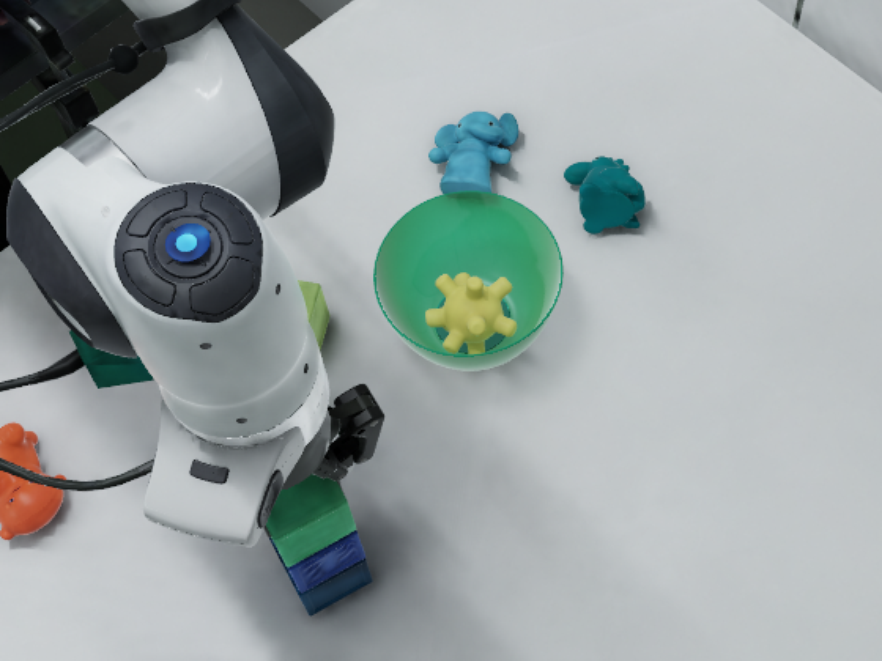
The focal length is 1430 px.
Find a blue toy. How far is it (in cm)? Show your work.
Location: (462, 145)
Endpoints: (430, 152), (509, 152)
Span in pixels = 509 - 430 = 79 px
True span ≈ 7.0 cm
Depth = focal length · true span / span in pixels = 1430 · 7.0 / 79 = 126.7 cm
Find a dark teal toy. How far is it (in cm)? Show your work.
Location: (597, 180)
Endpoints: (594, 159), (619, 224)
Span in pixels = √((619 - 594)² + (224 - 159)²) = 70 px
True span ≈ 6.3 cm
Depth = focal length · true span / span in pixels = 1430 · 6.3 / 70 = 128.7 cm
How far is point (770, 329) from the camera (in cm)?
118.8
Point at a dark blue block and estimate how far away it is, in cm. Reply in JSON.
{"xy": [344, 578], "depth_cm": 105.4}
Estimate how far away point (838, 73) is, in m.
1.32
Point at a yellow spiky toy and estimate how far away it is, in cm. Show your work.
Location: (482, 309)
Endpoints: (425, 313), (503, 313)
Span in pixels = 503 - 425 = 78 px
True span ≈ 6.3 cm
Depth = focal length · true span / span in pixels = 1430 · 6.3 / 78 = 115.5 cm
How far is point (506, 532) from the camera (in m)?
1.11
